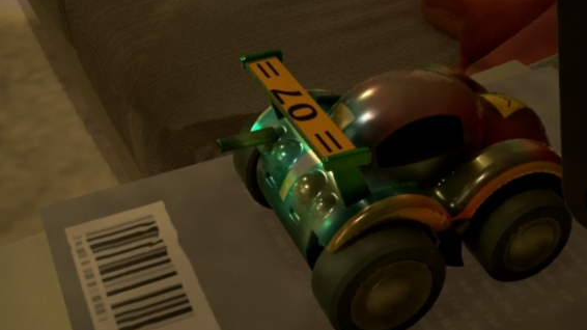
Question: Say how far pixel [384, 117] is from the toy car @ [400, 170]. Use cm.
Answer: Around 1.3 cm.

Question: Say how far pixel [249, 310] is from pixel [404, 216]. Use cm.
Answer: Around 4.8 cm.

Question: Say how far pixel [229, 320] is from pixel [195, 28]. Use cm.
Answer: Around 96.1 cm.

